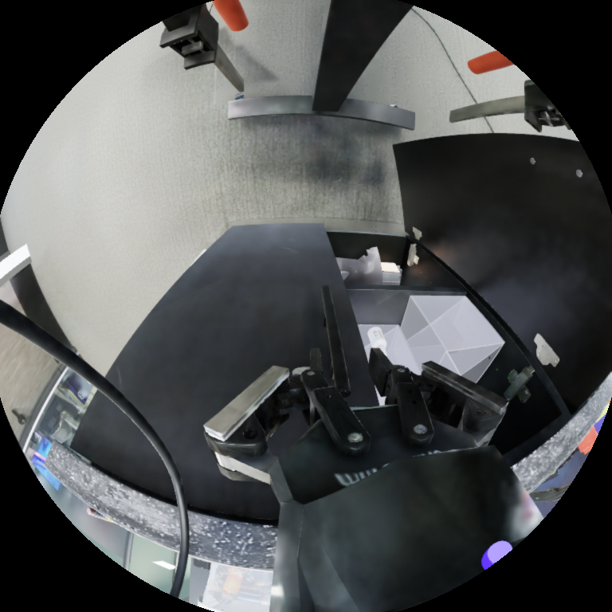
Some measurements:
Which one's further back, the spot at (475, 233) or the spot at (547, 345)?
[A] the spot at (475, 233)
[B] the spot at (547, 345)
[A] the spot at (475, 233)
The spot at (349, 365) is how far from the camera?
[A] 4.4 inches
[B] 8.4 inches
[B] 8.4 inches
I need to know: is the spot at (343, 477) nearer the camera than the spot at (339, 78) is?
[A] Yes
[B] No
[A] Yes
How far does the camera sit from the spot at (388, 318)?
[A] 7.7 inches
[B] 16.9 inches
[B] 16.9 inches
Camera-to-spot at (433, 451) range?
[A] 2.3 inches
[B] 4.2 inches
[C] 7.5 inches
[A] 2.3 inches
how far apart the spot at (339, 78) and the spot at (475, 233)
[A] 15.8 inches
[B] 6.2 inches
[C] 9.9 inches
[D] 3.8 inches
[A] 15.8 inches
